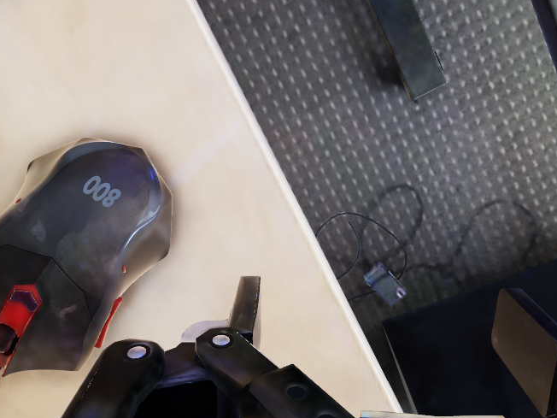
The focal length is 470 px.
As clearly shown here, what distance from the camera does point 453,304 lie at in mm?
1001

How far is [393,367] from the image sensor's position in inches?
43.25

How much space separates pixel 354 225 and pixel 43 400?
0.819 m

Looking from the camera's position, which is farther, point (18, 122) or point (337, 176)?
point (337, 176)

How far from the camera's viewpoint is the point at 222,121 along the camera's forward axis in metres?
0.212

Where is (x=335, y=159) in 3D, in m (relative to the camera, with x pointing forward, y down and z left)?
(0.979, -0.103, -0.118)

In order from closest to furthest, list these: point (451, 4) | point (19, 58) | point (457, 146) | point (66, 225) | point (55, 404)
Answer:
point (66, 225)
point (19, 58)
point (55, 404)
point (451, 4)
point (457, 146)

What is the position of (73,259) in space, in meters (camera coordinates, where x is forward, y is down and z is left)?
(0.189, 0.020, 0.080)

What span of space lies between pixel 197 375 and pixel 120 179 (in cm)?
11.0

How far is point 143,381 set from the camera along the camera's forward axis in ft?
0.328

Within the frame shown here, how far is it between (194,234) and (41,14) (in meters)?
0.114

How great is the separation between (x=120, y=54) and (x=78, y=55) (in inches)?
0.71

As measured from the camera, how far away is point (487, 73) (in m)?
0.933

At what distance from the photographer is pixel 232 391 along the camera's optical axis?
9.9cm

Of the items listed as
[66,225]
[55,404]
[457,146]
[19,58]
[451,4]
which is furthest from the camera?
[457,146]

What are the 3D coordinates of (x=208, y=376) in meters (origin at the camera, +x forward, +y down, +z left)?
(0.109, 0.038, 0.016)

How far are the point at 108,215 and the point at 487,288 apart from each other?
3.223ft

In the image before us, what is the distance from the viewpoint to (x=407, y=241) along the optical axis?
3.353 feet

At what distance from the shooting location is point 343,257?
1032 mm

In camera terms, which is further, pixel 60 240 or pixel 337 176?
pixel 337 176

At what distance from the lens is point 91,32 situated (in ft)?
0.667

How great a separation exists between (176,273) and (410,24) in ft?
2.503

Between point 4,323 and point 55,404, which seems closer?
point 4,323
